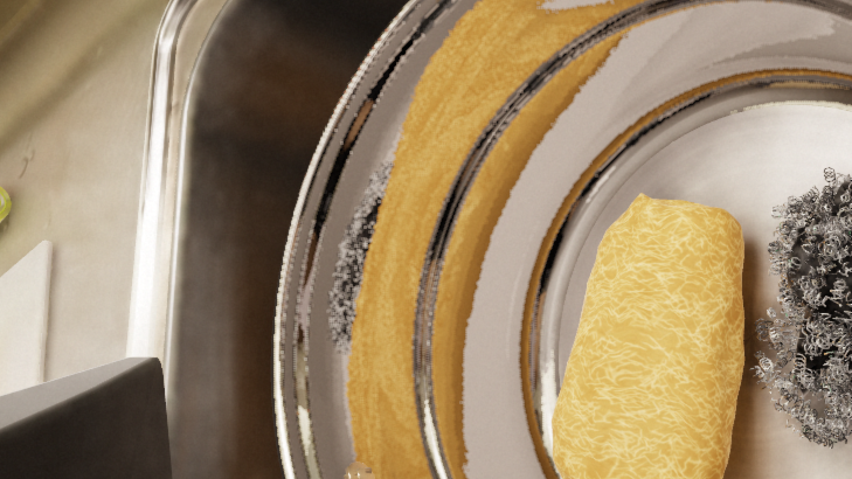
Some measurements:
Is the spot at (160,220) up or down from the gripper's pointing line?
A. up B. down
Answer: B.
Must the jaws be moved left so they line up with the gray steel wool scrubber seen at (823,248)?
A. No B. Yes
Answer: A.
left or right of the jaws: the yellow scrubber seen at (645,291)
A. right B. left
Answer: A.
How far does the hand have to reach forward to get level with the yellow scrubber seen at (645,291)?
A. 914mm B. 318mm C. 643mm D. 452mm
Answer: B.
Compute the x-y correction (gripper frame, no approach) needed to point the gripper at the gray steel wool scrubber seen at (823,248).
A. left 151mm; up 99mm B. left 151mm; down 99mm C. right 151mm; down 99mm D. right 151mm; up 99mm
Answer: C.
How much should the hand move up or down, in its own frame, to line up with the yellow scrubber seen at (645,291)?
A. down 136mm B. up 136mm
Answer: A.
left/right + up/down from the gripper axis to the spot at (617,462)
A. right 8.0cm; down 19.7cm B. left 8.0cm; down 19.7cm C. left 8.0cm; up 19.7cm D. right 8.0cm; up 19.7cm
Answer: A.
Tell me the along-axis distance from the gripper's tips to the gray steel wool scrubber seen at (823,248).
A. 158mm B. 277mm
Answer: B.
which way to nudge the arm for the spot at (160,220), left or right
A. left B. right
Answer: A.
